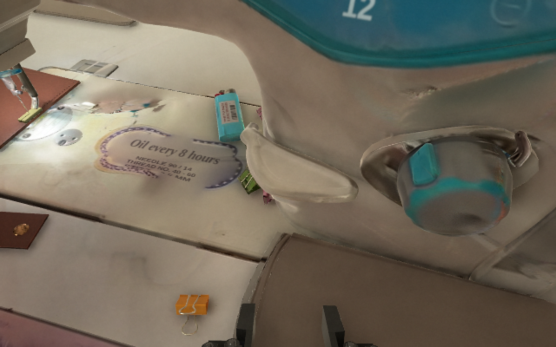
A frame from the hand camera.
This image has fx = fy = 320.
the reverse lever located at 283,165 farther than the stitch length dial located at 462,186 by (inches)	1.7
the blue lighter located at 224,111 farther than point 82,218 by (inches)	2.8
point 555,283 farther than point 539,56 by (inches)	4.1
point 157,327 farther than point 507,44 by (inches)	3.8
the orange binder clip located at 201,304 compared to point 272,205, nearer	orange binder clip located at 201,304
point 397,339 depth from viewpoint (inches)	7.6
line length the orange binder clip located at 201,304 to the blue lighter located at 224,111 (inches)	7.7
